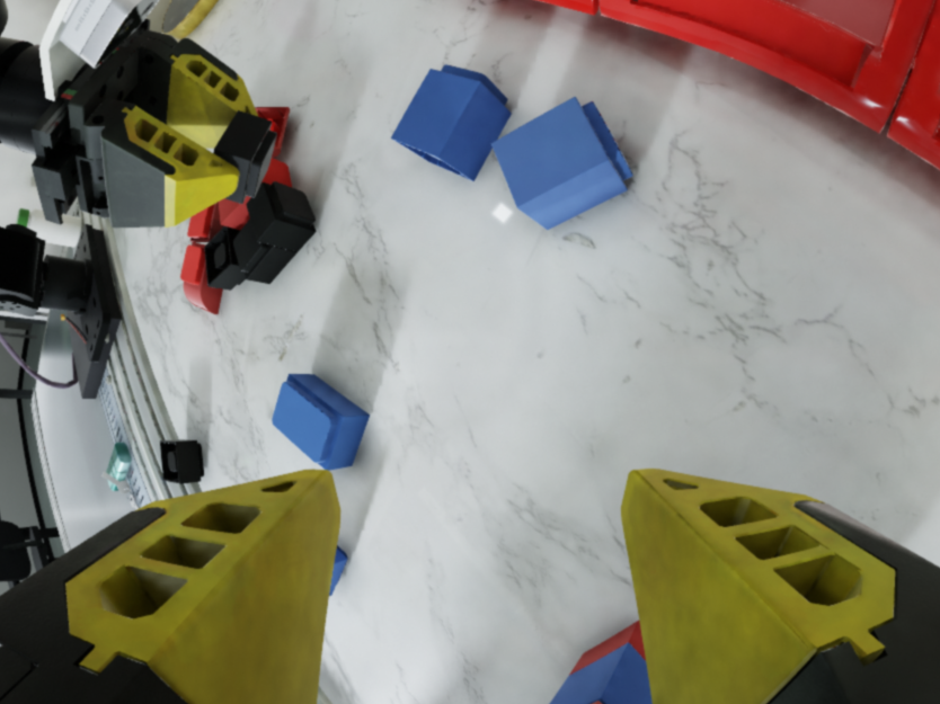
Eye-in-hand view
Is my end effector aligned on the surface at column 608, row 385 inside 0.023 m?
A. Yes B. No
B.
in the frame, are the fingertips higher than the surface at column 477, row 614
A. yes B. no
A.
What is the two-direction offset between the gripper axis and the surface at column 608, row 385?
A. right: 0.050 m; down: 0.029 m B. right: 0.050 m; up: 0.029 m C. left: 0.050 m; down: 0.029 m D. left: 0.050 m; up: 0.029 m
A.
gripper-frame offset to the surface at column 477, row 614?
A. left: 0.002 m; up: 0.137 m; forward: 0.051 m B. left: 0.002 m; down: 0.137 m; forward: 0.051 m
B.
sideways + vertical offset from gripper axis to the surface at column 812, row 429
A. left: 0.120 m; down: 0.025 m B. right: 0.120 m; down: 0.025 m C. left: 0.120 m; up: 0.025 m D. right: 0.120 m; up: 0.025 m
B.
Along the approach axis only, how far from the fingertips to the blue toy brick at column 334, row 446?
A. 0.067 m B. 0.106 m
B.
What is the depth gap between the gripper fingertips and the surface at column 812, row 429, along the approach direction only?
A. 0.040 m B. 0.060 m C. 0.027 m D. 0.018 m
A.
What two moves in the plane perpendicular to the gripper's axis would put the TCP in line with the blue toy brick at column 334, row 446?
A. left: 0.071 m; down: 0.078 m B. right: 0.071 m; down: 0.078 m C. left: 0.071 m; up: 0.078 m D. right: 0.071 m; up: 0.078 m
A.
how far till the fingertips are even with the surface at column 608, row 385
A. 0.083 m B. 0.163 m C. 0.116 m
A.
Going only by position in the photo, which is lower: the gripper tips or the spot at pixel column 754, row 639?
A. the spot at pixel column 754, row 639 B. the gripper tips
A.
